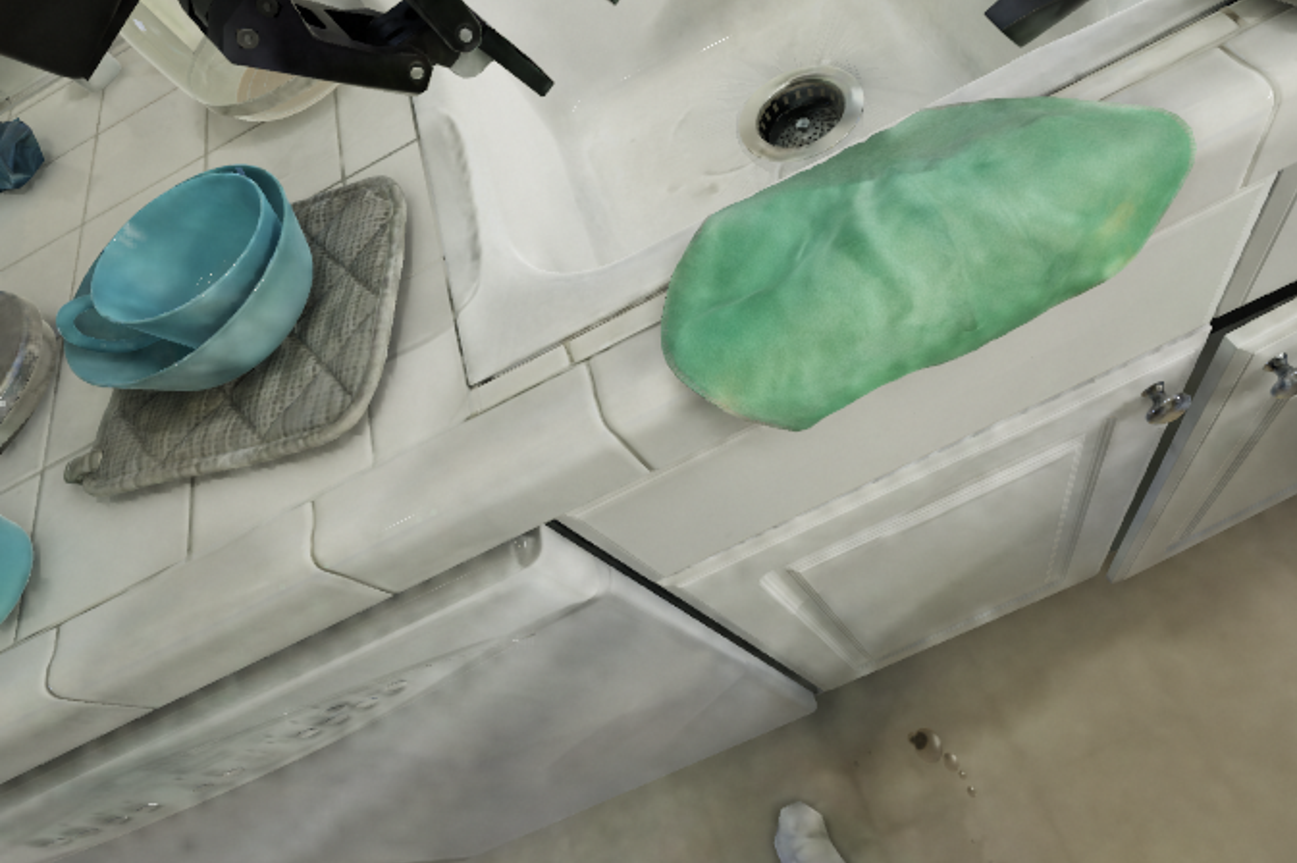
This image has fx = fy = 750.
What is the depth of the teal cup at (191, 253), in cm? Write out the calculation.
True size ≈ 12.4 cm
Endpoints: (107, 352), (254, 182)
Size in the image = √((254 − 107)² + (352 − 182)²) = 225 px
Distance = focal length × true size / size in the image = 750 × 12.4 / 225 = 41.3 cm
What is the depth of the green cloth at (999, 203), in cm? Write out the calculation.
True size ≈ 23.3 cm
Endpoints: (670, 368), (1177, 115)
Size in the image = √((1177 − 670)² + (368 − 115)²) = 567 px
Distance = focal length × true size / size in the image = 750 × 23.3 / 567 = 30.8 cm
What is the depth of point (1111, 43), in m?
0.34
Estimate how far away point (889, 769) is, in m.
1.08
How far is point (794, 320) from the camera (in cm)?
30.7
